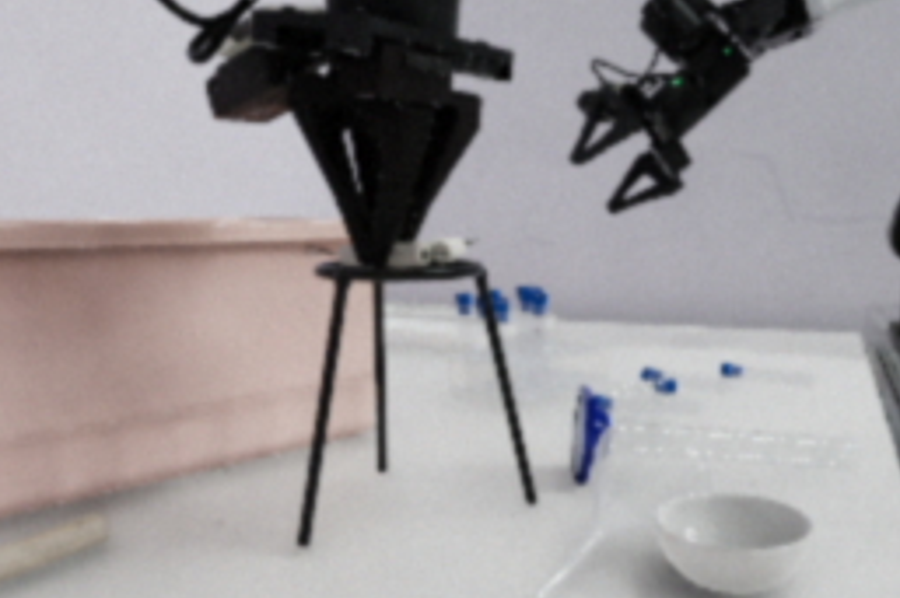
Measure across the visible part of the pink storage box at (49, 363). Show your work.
Physical size ≈ 14.7 cm
Opposite edges: (48, 221), (51, 506)
Size in pixels = √((51 − 48)² + (506 − 221)²) = 285 px
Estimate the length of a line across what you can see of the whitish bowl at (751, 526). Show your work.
Physical size ≈ 5.6 cm
Opposite edges: (661, 543), (808, 543)
Size in pixels = 808 − 661 = 147 px
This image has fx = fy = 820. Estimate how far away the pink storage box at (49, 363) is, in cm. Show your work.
Depth = focal length × physical size ÷ size in pixels = 820 × 14.7 ÷ 285 = 42.3 cm
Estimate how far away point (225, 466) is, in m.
0.498
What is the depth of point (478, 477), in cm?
47.9
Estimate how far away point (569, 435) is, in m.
0.566
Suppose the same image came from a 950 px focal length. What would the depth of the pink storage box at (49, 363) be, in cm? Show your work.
Depth = focal length × physical size ÷ size in pixels = 950 × 14.7 ÷ 285 = 49.0 cm
